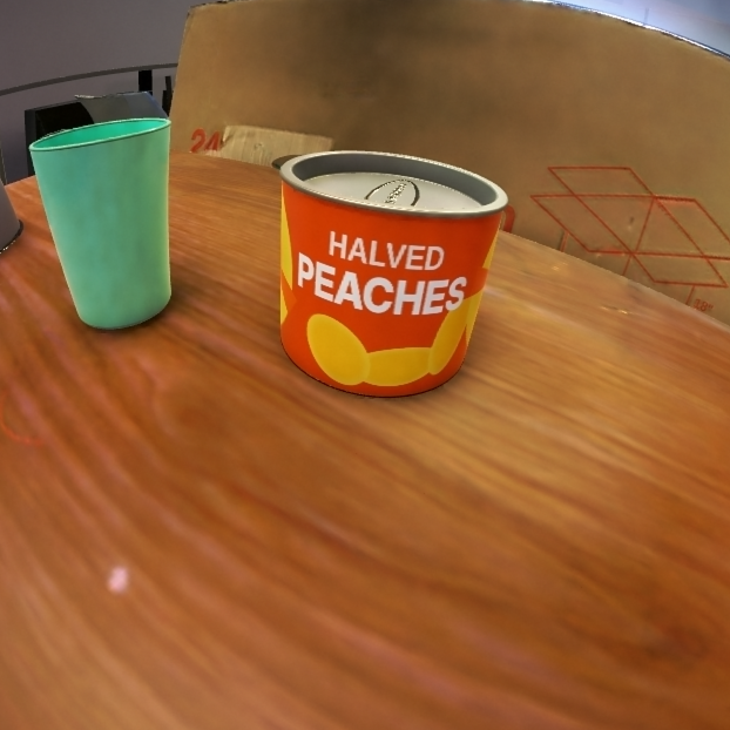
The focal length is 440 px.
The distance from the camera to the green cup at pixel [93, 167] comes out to 97 millimeters.
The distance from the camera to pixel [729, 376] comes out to 157 millimeters.
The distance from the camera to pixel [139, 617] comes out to 68 millimeters.
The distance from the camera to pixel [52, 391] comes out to 110 millimeters.
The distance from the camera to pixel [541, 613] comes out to 78 millimeters.
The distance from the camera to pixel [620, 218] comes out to 245 millimeters.
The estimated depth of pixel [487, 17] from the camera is 231 millimeters.
